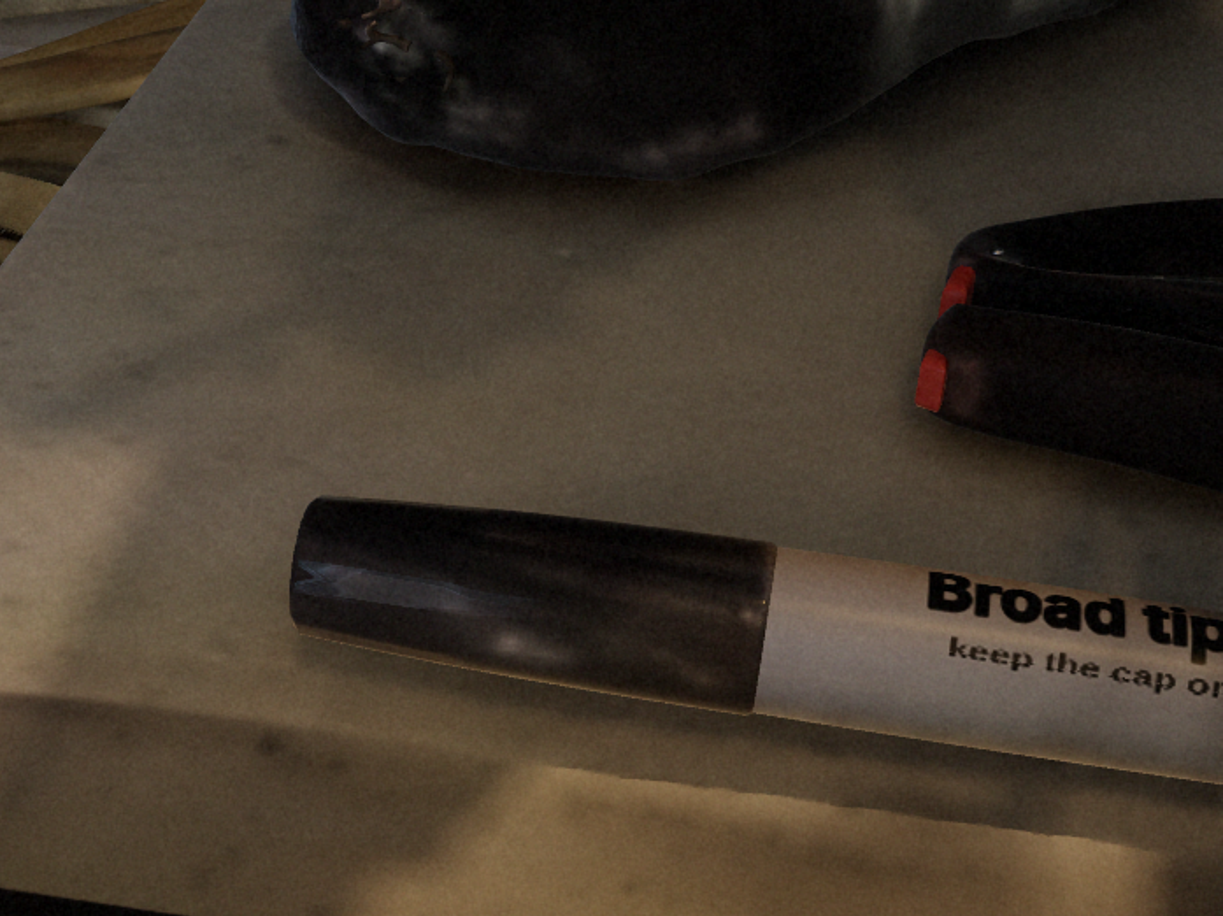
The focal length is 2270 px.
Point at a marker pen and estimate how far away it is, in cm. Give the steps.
Position in the image: (1109, 681)
Edges: (987, 748), (1012, 579)
Size in the image = √((1012 - 987)² + (748 - 579)²) = 171 px
Real size ≈ 1.8 cm
Depth = focal length · real size / size in the image = 2270 · 1.8 / 171 = 23.9 cm
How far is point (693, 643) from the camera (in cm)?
23.8
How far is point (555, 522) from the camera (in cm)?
24.4
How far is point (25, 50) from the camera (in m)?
0.694
